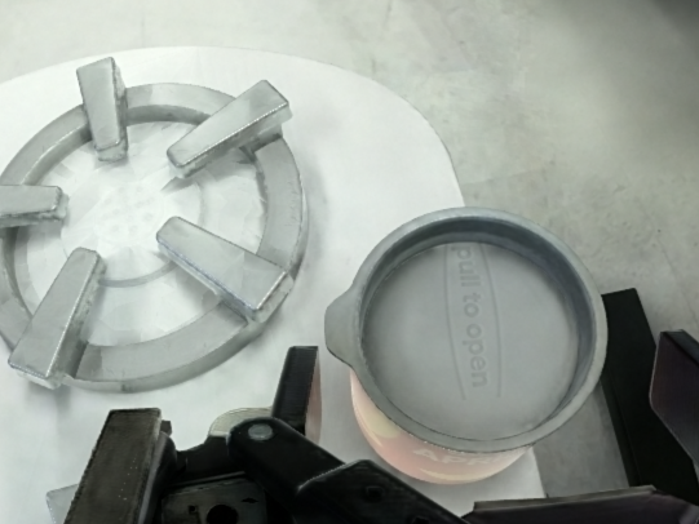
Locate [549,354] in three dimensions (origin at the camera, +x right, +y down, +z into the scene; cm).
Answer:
(5.2, 2.5, 16.4)

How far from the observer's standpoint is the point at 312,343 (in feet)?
0.707

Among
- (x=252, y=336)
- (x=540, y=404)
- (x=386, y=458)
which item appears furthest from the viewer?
(x=252, y=336)

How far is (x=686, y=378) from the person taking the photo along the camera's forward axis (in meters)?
0.135

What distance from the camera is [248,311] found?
19.7cm

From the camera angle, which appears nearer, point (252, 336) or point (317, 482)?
point (317, 482)

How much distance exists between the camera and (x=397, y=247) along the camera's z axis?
0.169 m

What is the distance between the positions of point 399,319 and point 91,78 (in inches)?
6.48

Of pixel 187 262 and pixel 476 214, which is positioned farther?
pixel 187 262

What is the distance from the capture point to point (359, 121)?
25.9 centimetres

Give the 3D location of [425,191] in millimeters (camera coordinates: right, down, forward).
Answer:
(29, -26, 242)

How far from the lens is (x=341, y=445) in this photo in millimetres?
199

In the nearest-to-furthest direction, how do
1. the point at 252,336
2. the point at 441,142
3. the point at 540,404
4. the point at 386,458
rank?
the point at 540,404 < the point at 386,458 < the point at 252,336 < the point at 441,142

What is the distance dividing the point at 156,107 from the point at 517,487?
198mm

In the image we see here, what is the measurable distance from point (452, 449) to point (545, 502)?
50mm

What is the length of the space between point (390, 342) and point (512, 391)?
0.034m

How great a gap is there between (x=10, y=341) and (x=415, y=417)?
5.58 inches

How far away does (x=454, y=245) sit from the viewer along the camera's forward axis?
0.180 meters

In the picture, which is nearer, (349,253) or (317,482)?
(317,482)

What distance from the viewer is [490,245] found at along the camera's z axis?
0.180 m

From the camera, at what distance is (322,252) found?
23.1 centimetres

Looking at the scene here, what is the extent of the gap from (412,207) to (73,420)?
0.144 m

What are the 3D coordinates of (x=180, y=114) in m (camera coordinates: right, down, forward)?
(-0.070, -0.060, 0.256)
